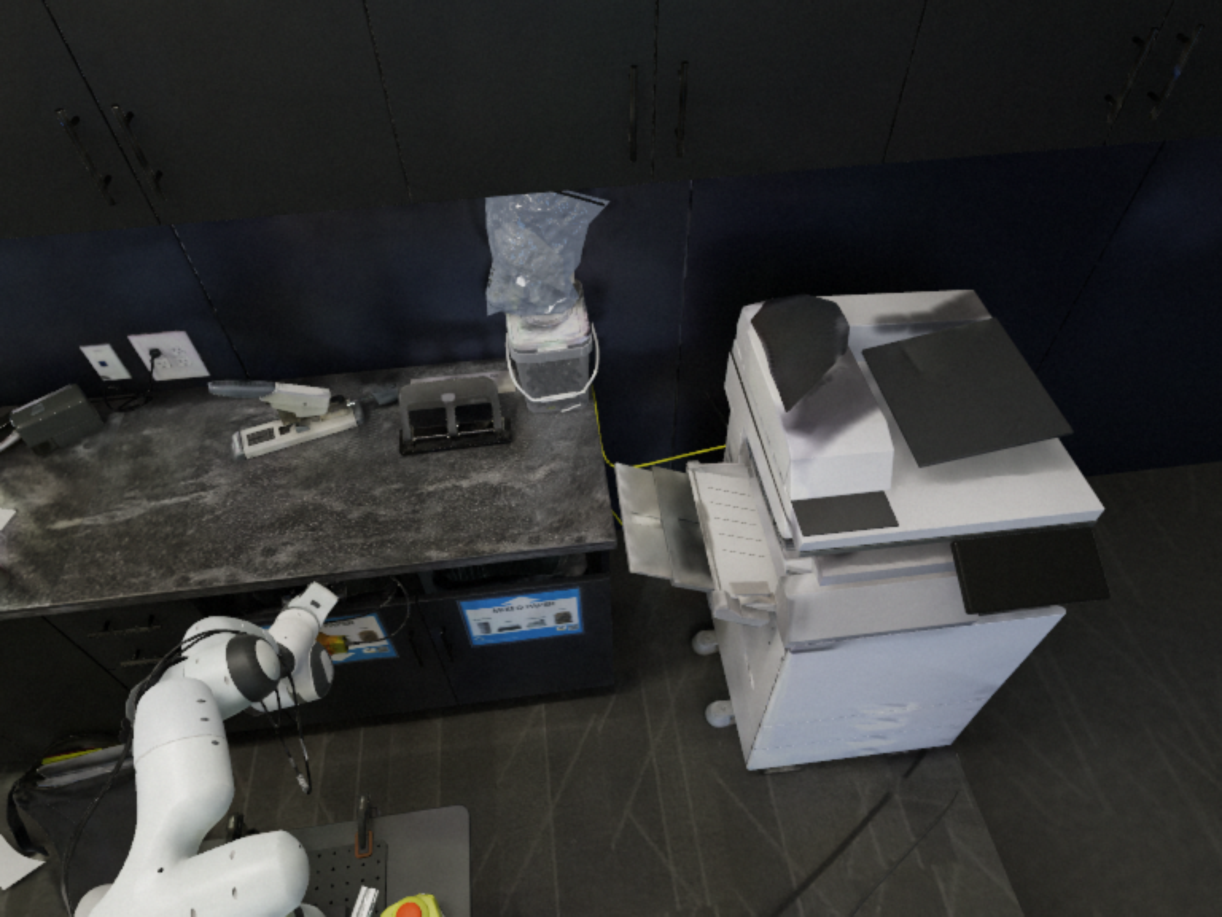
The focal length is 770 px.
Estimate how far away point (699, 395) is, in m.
2.29
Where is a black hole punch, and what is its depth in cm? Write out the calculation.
Location: (443, 398)
Edge pixels: (401, 420), (501, 410)
Span in the image = √((501 − 401)² + (420 − 410)²) = 100 px
Actual span ≈ 23.5 cm
Distance = focal length × actual span ÷ span in the image = 770 × 23.5 ÷ 100 = 180.9 cm
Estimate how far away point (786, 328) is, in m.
1.65
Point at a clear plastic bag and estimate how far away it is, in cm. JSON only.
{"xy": [530, 239], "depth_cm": 166.2}
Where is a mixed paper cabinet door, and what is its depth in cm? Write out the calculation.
Location: (551, 618)
Edge pixels: (437, 649), (612, 628)
Span in the image = √((612 − 437)² + (649 − 628)²) = 176 px
Actual span ≈ 45.3 cm
Distance = focal length × actual span ÷ span in the image = 770 × 45.3 ÷ 176 = 198.2 cm
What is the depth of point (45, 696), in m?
1.91
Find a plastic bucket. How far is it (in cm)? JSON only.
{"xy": [544, 371], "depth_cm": 181.0}
